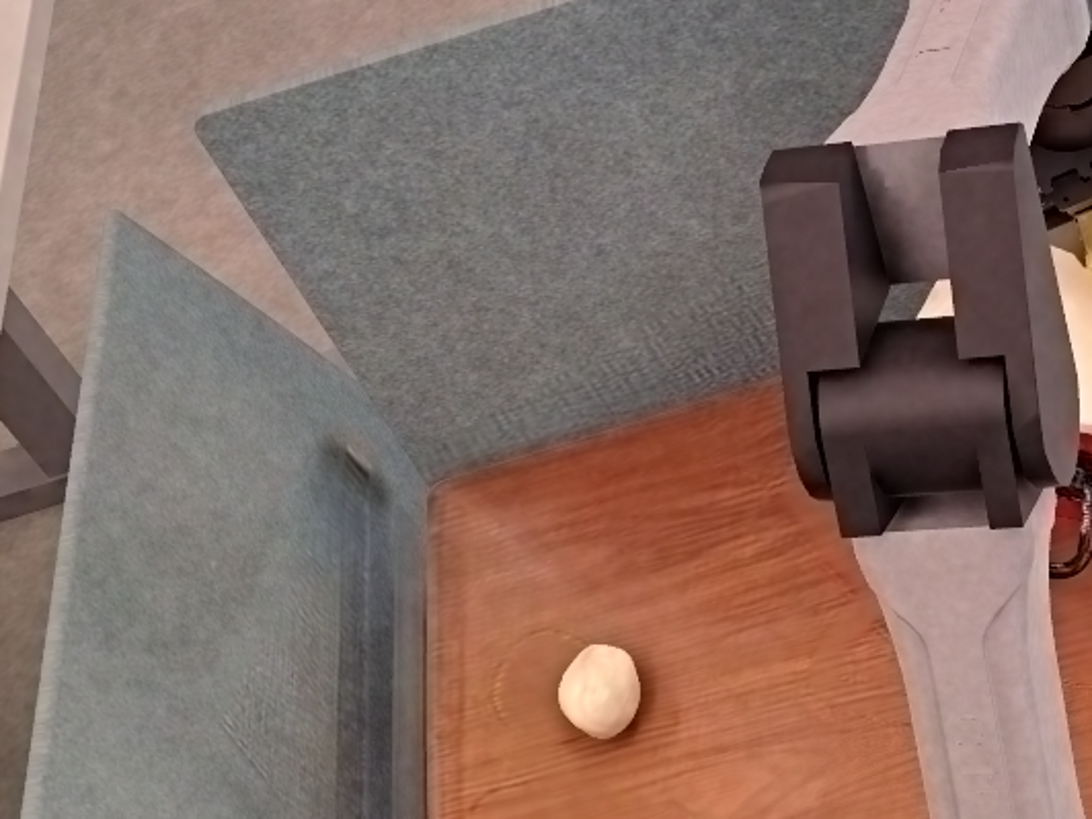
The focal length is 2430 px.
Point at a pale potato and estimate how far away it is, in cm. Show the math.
Pixel: (596, 696)
Opposite edges: (578, 726), (625, 651)
Size in pixels = sqrt((625 - 578)^2 + (726 - 651)^2) = 89 px
Real size ≈ 4.7 cm
Depth = focal length * real size / size in pixels = 2430 * 4.7 / 89 = 128.3 cm
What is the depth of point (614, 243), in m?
1.341
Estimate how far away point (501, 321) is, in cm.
137.4
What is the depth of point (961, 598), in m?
0.848
